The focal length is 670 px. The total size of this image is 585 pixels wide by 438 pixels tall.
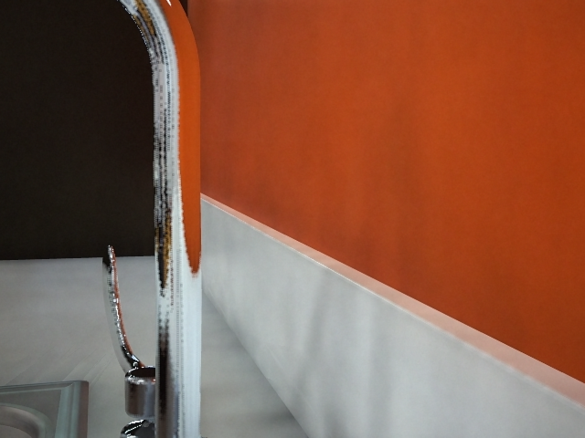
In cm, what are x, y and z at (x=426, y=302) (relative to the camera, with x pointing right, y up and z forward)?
(5.5, -3.4, 27.4)

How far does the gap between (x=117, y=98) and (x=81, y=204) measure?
0.16m

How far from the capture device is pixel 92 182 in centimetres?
95.9

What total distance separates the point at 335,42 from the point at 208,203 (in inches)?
14.66

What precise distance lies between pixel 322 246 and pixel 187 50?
0.20 meters

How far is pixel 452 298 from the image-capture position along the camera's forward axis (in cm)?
25.4

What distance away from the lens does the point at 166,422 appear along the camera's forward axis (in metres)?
0.24

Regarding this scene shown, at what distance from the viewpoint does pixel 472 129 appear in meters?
0.24

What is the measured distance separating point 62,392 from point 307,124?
239 mm

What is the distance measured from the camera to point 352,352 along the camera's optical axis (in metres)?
0.32

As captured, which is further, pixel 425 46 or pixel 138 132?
pixel 138 132

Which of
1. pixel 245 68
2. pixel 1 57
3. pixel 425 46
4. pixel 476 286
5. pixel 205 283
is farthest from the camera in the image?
pixel 1 57

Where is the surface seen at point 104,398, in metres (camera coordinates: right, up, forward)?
(-0.123, -0.118, 0.442)

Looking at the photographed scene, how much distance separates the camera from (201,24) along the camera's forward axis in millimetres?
844

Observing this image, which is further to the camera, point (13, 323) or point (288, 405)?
point (13, 323)

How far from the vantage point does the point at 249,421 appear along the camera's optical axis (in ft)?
1.34

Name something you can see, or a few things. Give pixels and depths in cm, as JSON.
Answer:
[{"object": "faucet handle", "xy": [133, 368], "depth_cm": 30.6}, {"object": "faucet spout", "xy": [175, 185], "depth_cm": 23.1}]

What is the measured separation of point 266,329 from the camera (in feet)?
1.58
